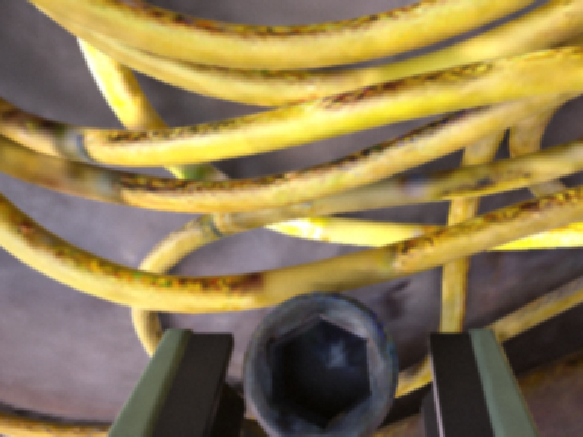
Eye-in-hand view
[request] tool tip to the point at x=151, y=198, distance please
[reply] 1.8 inches
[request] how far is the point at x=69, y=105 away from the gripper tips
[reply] 2.8 inches
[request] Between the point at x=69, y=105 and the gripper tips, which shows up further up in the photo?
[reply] the point at x=69, y=105
